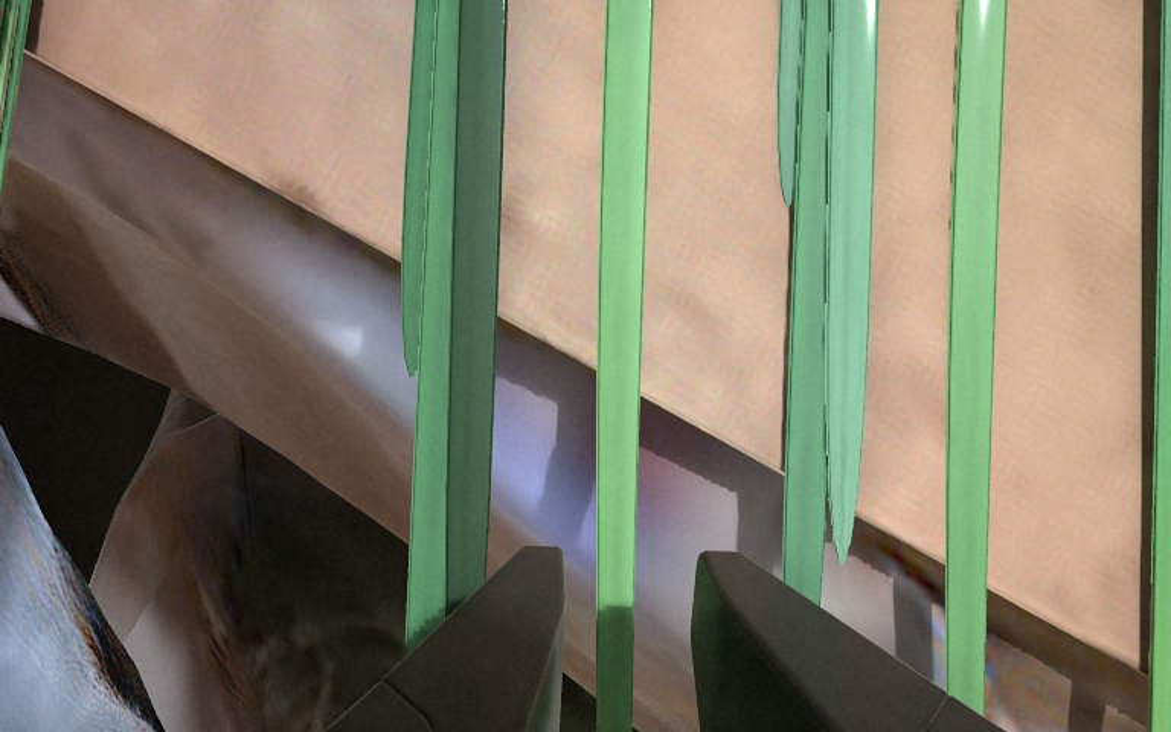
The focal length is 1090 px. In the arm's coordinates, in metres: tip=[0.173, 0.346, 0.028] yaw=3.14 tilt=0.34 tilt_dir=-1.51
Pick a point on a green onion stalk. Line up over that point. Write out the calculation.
Green onion stalk: at (450, 456)
Going straight down, the gripper lands at: (617, 568)
Offset right in the picture ≈ -0.020 m
Offset up in the picture ≈ 0.012 m
Picture right, in the arm's axes = (cos(yaw), sin(yaw)) = (cos(3.14), sin(3.14)) = (-1.000, 0.002)
Picture up, in the arm's axes = (-sin(yaw), cos(yaw)) = (-0.002, -1.000)
Move = offset right · picture right + offset up · picture up = -0.020 · (-1.000, 0.002) + 0.012 · (-0.002, -1.000) = (0.020, -0.012) m
New position = tip + move = (0.173, 0.346) + (0.020, -0.012) = (0.193, 0.334) m
Length of the move = √(0.020² + (-0.012)²) = 0.023 m
Lined up before the move (within 0.02 m)? 0.023 ≥ 0.02, so no
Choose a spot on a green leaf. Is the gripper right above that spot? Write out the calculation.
Green leaf: at (619, 414)
Going straight down, the gripper lands at: (617, 568)
Offset right in the picture ≈ 0.000 m
Offset up in the picture ≈ 0.018 m
Picture right, in the arm's axes = (cos(yaw), sin(yaw)) = (cos(3.14), sin(3.14)) = (-1.000, 0.002)
Picture up, in the arm's axes = (-sin(yaw), cos(yaw)) = (-0.002, -1.000)
Move = offset right · picture right + offset up · picture up = 0.000 · (-1.000, 0.002) + 0.018 · (-0.002, -1.000) = (0.000, -0.018) m
New position = tip + move = (0.173, 0.346) + (0.000, -0.018) = (0.173, 0.328) m
Length of the move = √(0.000² + (-0.018)²) = 0.018 m
Lined up (within 0.02 m)? 0.018 < 0.02, so yes
